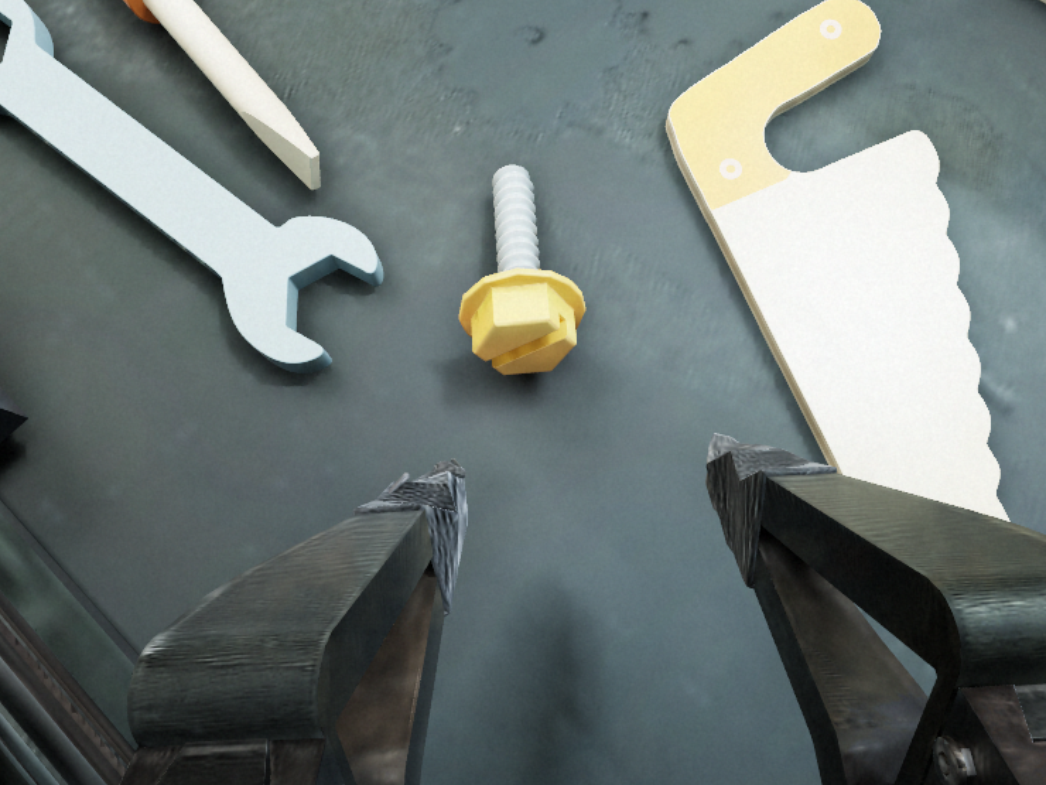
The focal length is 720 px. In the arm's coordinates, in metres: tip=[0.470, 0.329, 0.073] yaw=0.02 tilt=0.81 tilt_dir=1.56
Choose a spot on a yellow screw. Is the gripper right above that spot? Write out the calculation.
Yellow screw: at (526, 301)
Where the gripper would land: (569, 498)
Offset right in the image ≈ -0.009 m
Offset up in the image ≈ 0.046 m
Image right, in the arm's axes = (cos(yaw), sin(yaw)) = (cos(0.02), sin(0.02)) = (1.000, 0.020)
Image up, in the arm's axes = (-sin(yaw), cos(yaw)) = (-0.020, 1.000)
Move = offset right × image right + offset up × image up = -0.009 × (1.000, 0.020) + 0.046 × (-0.020, 1.000) = (-0.010, 0.046) m
Goal = tip + move = (0.470, 0.329) + (-0.010, 0.046) = (0.460, 0.375) m
Length of the move = √((-0.010)² + 0.046²) = 0.047 m
Lined up (within 0.02 m)? 0.047 ≥ 0.02, so no
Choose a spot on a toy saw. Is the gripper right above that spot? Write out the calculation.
Toy saw: at (844, 299)
Where the gripper would land: (569, 498)
Offset right in the image ≈ 0.083 m
Offset up in the image ≈ 0.052 m
Image right, in the arm's axes = (cos(yaw), sin(yaw)) = (cos(0.02), sin(0.02)) = (1.000, 0.020)
Image up, in the arm's axes = (-sin(yaw), cos(yaw)) = (-0.020, 1.000)
Move = offset right × image right + offset up × image up = 0.083 × (1.000, 0.020) + 0.052 × (-0.020, 1.000) = (0.082, 0.054) m
Goal = tip + move = (0.470, 0.329) + (0.082, 0.054) = (0.552, 0.383) m
Length of the move = √(0.082² + 0.054²) = 0.098 m
Lined up (within 0.02 m)? 0.098 ≥ 0.02, so no
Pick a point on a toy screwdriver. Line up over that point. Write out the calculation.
Toy screwdriver: at (167, 4)
Where the gripper would land: (569, 498)
Offset right in the image ≈ -0.105 m
Offset up in the image ≈ 0.149 m
Image right, in the arm's axes = (cos(yaw), sin(yaw)) = (cos(0.02), sin(0.02)) = (1.000, 0.020)
Image up, in the arm's axes = (-sin(yaw), cos(yaw)) = (-0.020, 1.000)
Move = offset right × image right + offset up × image up = -0.105 × (1.000, 0.020) + 0.149 × (-0.020, 1.000) = (-0.108, 0.147) m
Goal = tip + move = (0.470, 0.329) + (-0.108, 0.147) = (0.362, 0.476) m
Length of the move = √((-0.108)² + 0.147²) = 0.182 m
Lined up before the move (within 0.02 m)? 0.182 ≥ 0.02, so no
